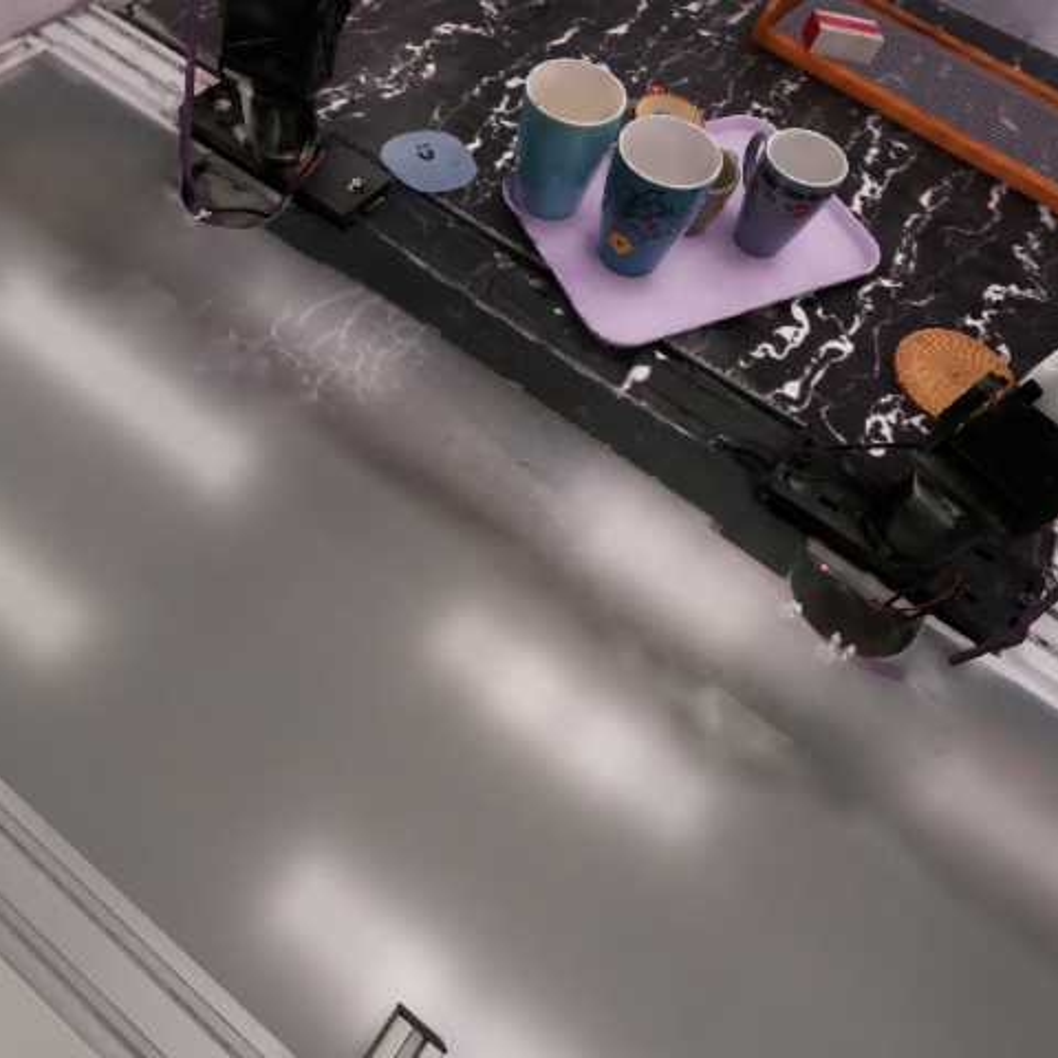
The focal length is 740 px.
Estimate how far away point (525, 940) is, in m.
0.423
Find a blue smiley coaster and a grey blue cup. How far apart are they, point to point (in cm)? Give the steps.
Blue smiley coaster: pixel (455, 170), depth ≈ 69.2 cm
Grey blue cup: pixel (805, 159), depth ≈ 64.0 cm
Difference across the image ≈ 30.2 cm
Depth difference = 69.2 - 64.0 = 5.2 cm
Straight-line distance = sqrt(difference across the image^2 + depth difference^2) = sqrt(30.2^2 + 5.2^2) = 30.6 cm
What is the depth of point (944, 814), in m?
0.476
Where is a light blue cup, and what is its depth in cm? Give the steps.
Location: (589, 106)
Edge pixels: (518, 132), (610, 149)
Apparent size = sqrt((610 - 518)^2 + (149 - 132)^2) = 94 px
Real size ≈ 7.7 cm
Distance = focal length * real size / apparent size = 740 * 7.7 / 94 = 60.6 cm
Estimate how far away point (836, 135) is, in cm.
77.3
